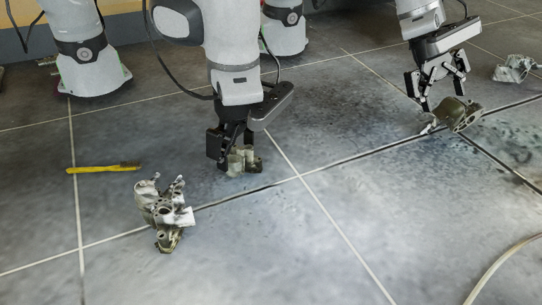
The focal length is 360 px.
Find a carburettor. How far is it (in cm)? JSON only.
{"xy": [155, 200], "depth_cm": 61.3}
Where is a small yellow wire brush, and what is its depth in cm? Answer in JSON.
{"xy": [119, 167], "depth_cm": 74.9}
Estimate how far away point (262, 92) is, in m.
0.55
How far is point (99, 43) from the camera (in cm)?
87.8
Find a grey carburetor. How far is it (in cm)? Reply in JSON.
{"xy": [516, 63], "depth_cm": 100.5}
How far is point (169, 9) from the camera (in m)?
0.53
